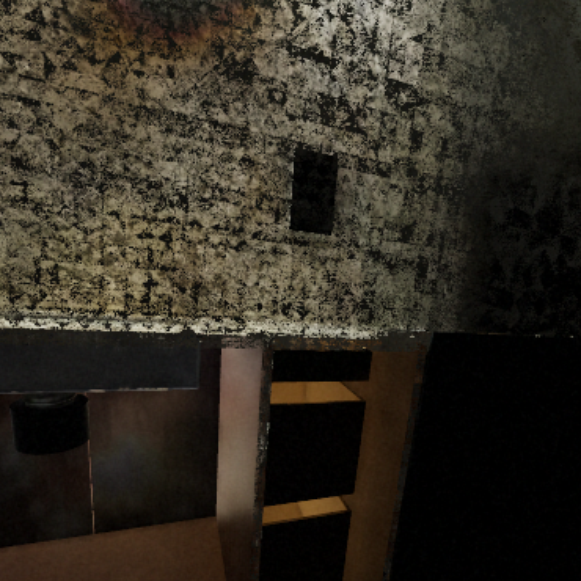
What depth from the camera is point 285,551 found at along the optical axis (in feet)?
2.741

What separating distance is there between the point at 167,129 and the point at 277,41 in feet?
0.612

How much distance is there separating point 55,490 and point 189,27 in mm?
1159

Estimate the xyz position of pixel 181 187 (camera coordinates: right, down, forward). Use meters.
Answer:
(-0.130, -0.116, 0.584)

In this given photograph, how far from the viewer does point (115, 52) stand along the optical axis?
1.900ft

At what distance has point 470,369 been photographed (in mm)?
763

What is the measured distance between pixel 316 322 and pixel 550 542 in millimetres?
991

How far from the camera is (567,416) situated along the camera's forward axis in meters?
0.856

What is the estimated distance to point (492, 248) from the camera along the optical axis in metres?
0.743

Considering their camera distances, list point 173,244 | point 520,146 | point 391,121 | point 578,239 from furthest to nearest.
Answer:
point 578,239
point 520,146
point 391,121
point 173,244

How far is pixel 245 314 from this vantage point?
638 millimetres

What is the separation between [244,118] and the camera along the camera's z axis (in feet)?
2.030

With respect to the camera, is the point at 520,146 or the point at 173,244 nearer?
the point at 173,244

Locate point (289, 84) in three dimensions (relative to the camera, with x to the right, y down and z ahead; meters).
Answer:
(0.013, -0.260, 0.608)

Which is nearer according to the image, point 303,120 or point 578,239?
point 303,120

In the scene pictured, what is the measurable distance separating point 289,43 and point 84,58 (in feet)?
0.819

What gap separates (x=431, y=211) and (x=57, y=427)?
0.783 m

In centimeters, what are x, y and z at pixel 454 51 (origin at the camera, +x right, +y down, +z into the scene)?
(27.9, -36.4, 68.8)

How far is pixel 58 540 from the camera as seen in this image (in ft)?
3.643

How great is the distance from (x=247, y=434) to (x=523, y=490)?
0.733 metres

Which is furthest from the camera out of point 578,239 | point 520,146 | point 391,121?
point 578,239

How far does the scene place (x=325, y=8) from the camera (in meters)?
0.635
